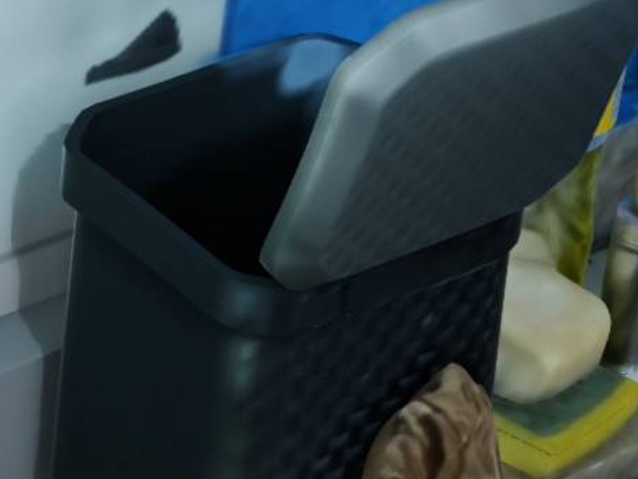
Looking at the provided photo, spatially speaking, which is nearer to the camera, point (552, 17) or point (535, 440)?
point (552, 17)

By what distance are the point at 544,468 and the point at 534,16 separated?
0.37 meters

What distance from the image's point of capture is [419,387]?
1.83m

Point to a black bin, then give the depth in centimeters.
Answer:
(284, 259), 170.5 centimeters

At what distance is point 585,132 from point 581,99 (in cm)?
3.1

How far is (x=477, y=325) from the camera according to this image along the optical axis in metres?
1.84

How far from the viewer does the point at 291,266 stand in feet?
5.61

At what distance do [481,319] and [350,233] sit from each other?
5.93 inches

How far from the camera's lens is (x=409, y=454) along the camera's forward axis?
1.79m

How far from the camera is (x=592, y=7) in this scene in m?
1.69

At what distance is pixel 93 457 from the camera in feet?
6.13

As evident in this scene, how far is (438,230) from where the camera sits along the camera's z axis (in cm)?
175.7

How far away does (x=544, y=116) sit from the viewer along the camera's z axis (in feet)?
5.70

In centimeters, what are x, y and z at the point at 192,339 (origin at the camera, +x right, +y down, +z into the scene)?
(-5.4, 4.3, 178.7)

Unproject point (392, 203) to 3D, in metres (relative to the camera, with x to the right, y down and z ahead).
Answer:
(0.030, -0.015, 1.713)

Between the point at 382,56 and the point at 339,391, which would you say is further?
the point at 339,391

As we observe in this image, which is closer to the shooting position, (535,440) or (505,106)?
(505,106)

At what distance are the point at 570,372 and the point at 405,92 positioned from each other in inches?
15.50
